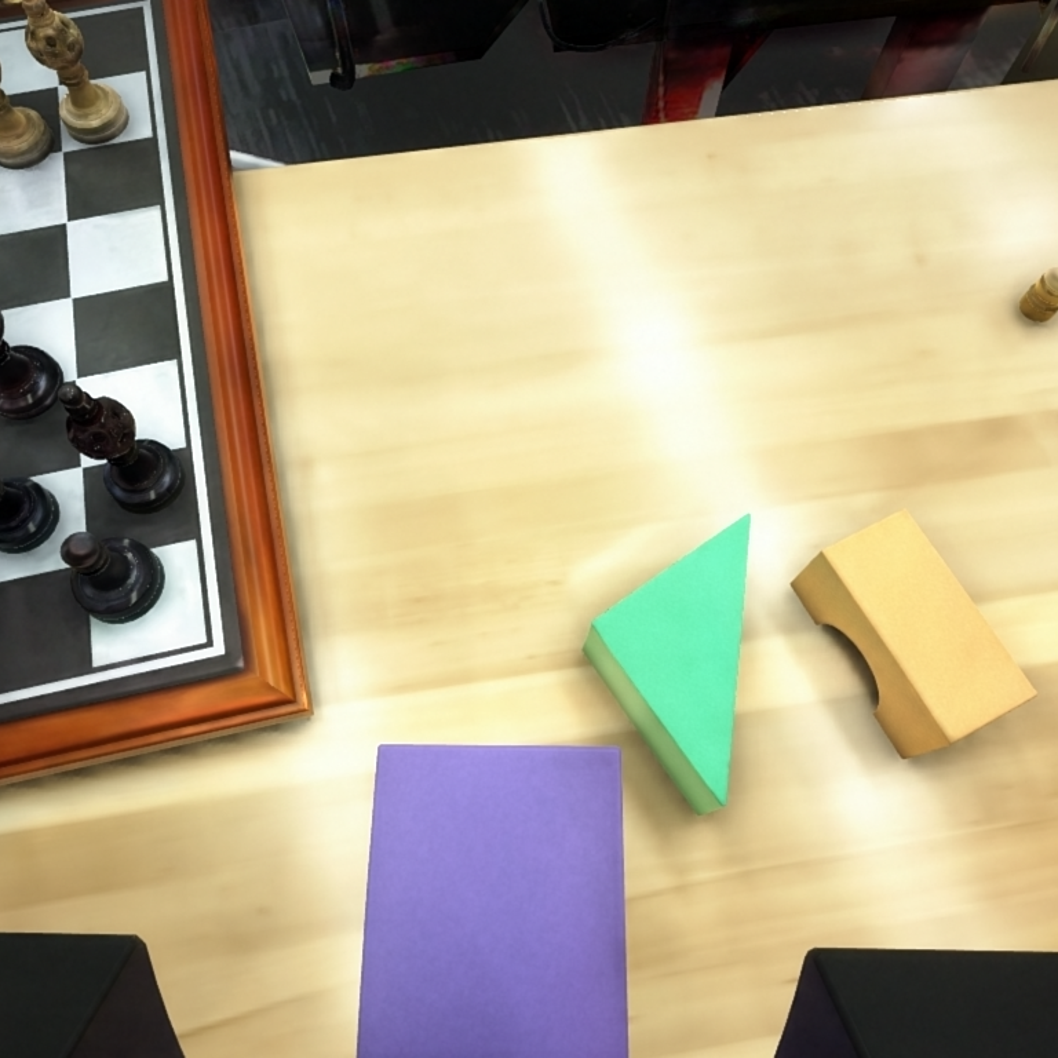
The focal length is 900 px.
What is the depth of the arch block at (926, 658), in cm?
29.5
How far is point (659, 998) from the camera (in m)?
0.300
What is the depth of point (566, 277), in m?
0.406
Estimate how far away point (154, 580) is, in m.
0.321
